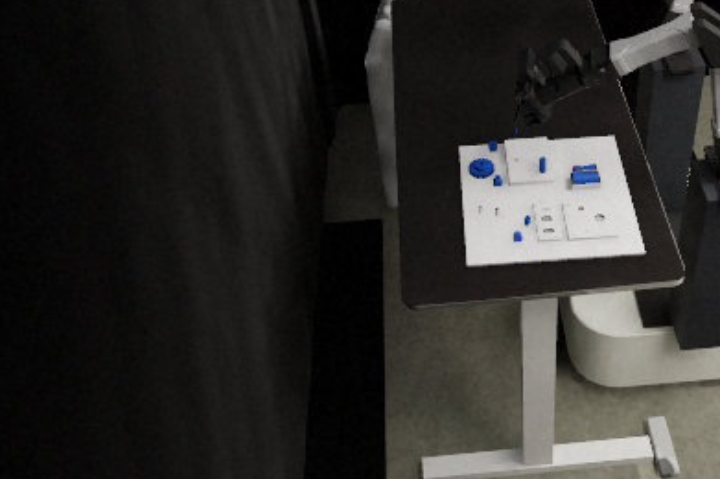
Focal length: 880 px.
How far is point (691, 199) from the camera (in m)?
2.15
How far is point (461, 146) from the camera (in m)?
2.19
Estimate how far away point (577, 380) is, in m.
2.67
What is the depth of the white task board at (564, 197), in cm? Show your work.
Actual span ≈ 38.5 cm
Opposite edges: (462, 205), (629, 193)
Span in the image = √((629 − 462)² + (205 − 193)²) = 167 px
Distance = focal length × actual span / span in the image = 880 × 38.5 / 167 = 202.9 cm
